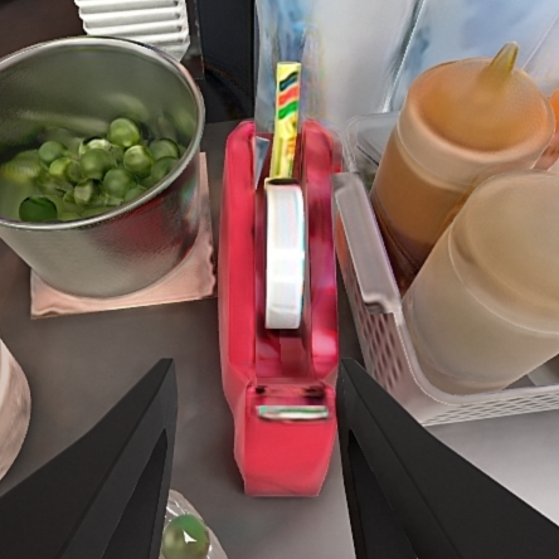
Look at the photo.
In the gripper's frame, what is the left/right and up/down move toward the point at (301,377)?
Shift 1 in to the right and 5 in down.
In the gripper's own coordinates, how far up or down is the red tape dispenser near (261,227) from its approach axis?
It's 3 in down in the gripper's frame.
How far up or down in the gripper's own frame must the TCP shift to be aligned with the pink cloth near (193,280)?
Move the gripper 4 in down.
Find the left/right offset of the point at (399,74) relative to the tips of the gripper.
It comes to 4 in to the right.
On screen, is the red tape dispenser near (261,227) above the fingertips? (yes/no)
Yes.
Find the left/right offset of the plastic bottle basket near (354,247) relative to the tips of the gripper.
It comes to 2 in to the right.
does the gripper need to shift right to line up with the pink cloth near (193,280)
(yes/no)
No.
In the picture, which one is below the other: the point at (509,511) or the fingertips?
In the picture, the point at (509,511) is below the fingertips.
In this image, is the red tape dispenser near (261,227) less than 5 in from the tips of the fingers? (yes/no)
No.
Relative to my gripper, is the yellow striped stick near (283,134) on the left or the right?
Going by the photo, right.
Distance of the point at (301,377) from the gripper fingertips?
That's about 7 in.
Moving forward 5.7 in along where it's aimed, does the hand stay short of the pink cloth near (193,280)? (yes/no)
Yes.
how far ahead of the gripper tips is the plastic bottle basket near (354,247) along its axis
Roughly 5 in.
